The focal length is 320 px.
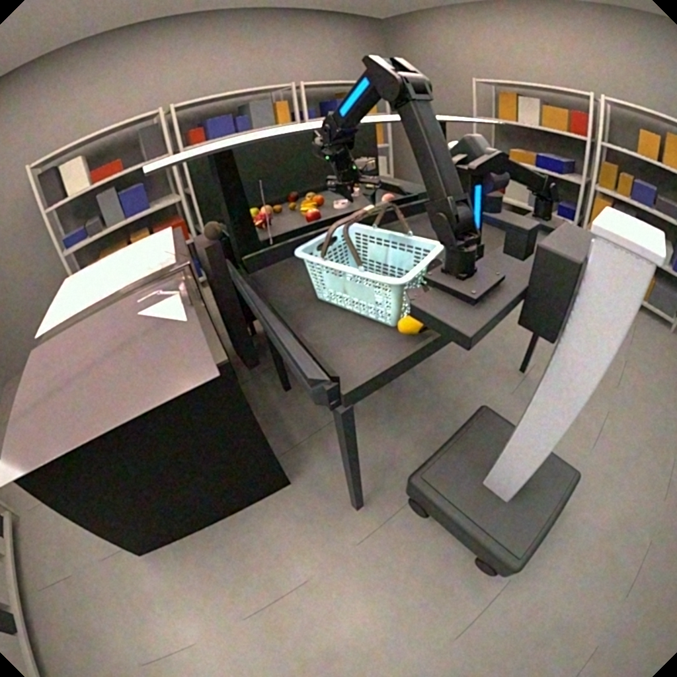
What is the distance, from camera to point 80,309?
4.079ft

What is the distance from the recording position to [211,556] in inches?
44.24

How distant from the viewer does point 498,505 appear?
965 mm

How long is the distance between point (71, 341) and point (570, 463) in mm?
2439

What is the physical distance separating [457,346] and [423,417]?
0.63 metres

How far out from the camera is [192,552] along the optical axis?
113.3cm

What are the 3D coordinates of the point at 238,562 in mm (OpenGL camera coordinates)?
(-439, -981, -1107)

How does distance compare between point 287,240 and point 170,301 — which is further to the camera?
point 287,240

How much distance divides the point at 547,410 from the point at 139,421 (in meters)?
1.12

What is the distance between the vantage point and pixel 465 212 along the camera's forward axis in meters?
0.50

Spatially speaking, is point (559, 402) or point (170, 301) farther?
point (170, 301)

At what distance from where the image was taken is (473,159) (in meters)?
0.59

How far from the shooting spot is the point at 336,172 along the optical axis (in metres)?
0.73

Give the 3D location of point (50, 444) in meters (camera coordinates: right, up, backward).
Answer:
(-0.854, -0.315, -0.631)

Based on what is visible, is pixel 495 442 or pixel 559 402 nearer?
pixel 559 402

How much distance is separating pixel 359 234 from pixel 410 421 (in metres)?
1.00

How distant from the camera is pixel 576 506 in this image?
107.2 cm
